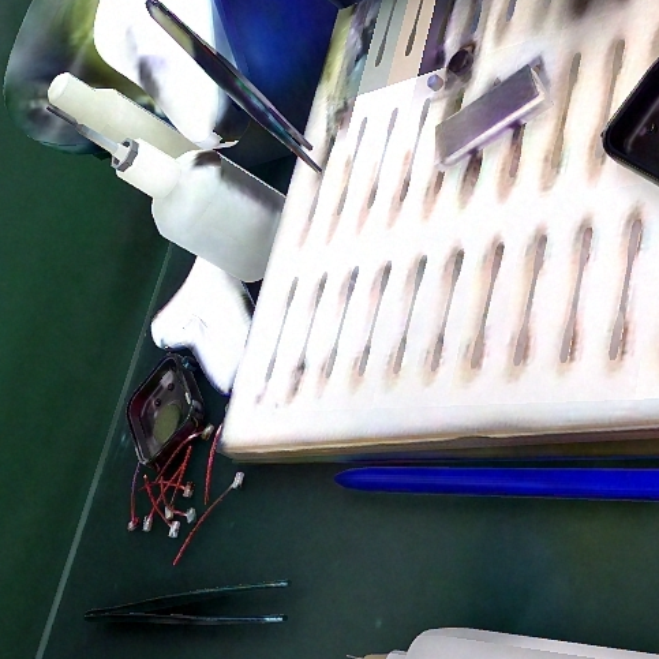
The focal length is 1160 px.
Q: Distance of the black tweezers at pixel (130, 610) from the lens?
A) 9.4 inches B) 17.5 inches C) 5.0 inches D) 2.7 inches
A: B
Q: I need to know which is nearer the camera, the watch case at pixel (154, 415) or the small grey block at pixel (530, 98).
A) the watch case B) the small grey block
A: B
Q: Need the closer of the long blue rod at pixel (480, 479) and the white squeeze bottle at pixel (217, 208) to the camera.
A) the long blue rod B) the white squeeze bottle
A: A
Q: Which is farther away in this picture, the spot at (97, 123) or the spot at (595, 179)?
A) the spot at (97, 123) B) the spot at (595, 179)
A: A
Q: What's the range from the camera to the spot at (354, 354)?
A) 15.7 inches B) 7.4 inches C) 1.7 inches D) 3.5 inches
A: A
Q: what depth is the spot at (348, 44) at
A) 19.1 inches B) 36.9 inches
A: A
Q: The spot at (640, 392) closer than the spot at (262, 210)?
A) No B) Yes
A: B
Q: Work out how far the long blue rod at pixel (480, 479) is from the spot at (595, 179).
A) 7.8 inches B) 1.9 inches C) 3.8 inches
A: C
